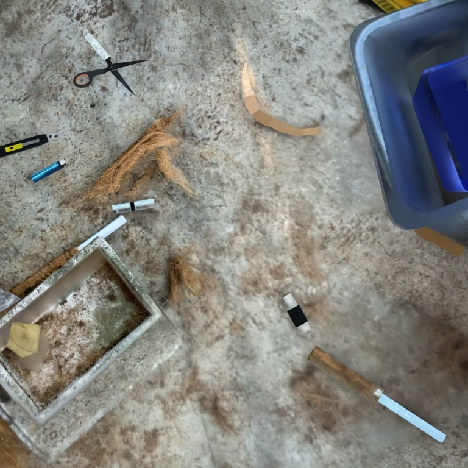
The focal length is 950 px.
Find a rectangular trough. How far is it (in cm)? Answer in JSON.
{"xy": [71, 350], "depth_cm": 199.6}
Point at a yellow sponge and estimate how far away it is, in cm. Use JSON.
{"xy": [21, 331], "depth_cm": 197.4}
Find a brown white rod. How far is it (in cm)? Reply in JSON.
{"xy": [330, 362], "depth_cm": 200.6}
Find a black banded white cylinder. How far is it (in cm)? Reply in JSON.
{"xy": [298, 323], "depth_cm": 201.9}
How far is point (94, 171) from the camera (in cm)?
202.6
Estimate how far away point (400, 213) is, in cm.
182.2
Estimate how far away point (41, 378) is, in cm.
198.7
